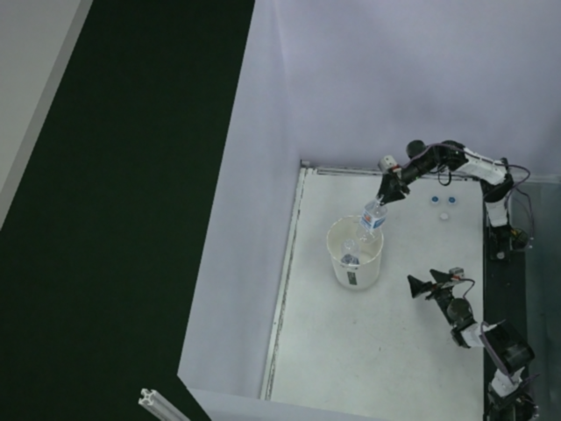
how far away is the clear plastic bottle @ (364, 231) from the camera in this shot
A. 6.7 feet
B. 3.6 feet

A.

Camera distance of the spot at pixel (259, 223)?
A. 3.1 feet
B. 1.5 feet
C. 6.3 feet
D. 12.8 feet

C.

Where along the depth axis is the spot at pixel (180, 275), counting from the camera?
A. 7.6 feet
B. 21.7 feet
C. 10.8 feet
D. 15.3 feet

C.

